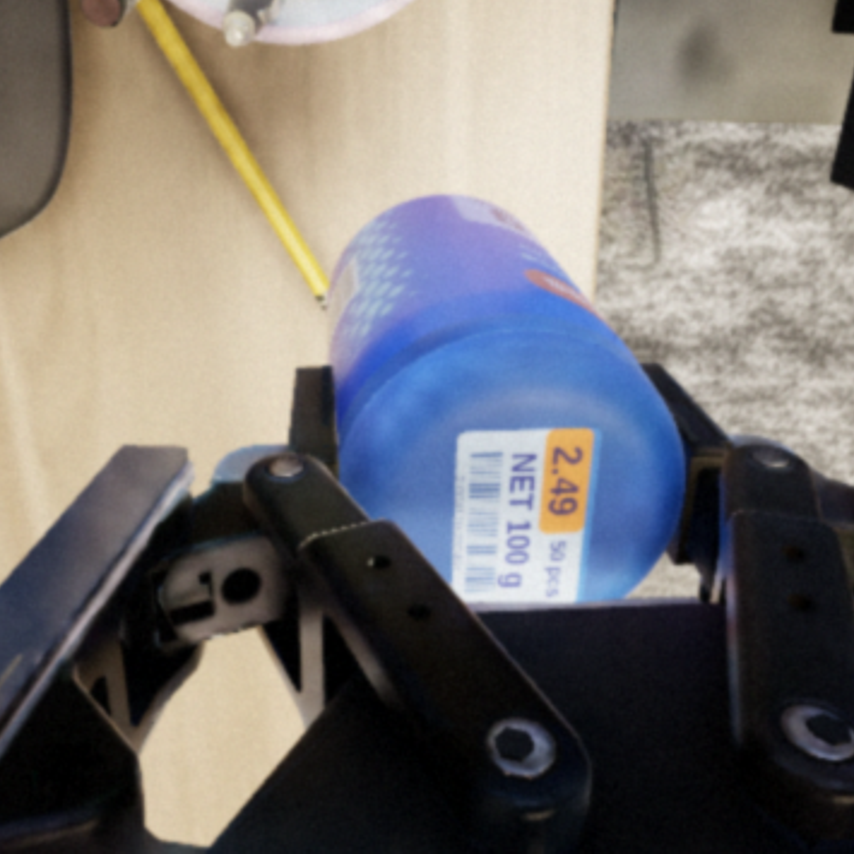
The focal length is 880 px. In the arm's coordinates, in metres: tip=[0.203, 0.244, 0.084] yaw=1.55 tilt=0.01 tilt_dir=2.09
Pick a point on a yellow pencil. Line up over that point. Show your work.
Yellow pencil: pixel (167, 34)
Going straight down, the gripper lands at: (459, 366)
Gap right in the picture ~ -0.078 m
Gap up in the picture ~ 0.059 m
Picture right, in the arm's axes = (cos(yaw), sin(yaw)) = (cos(1.55), sin(1.55)) = (0.021, 1.000)
Picture up, in the arm's axes = (-sin(yaw), cos(yaw)) = (-1.000, 0.021)
Move = gap right * picture right + gap up * picture up = -0.078 * (0.021, 1.000) + 0.059 * (-1.000, 0.021) = (-0.061, -0.077) m
New position = tip + move = (0.203, 0.244) + (-0.061, -0.077) = (0.142, 0.167) m
Length of the move = sqrt((-0.061)**2 + (-0.077)**2) = 0.098 m
Already lined up (within 0.02 m)? 0.098 >= 0.02, so no
